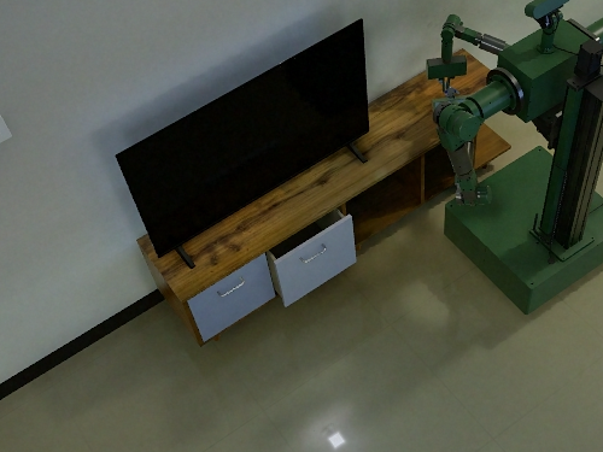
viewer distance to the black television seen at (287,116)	10 ft.
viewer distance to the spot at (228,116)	10 ft.
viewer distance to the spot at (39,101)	9 ft.
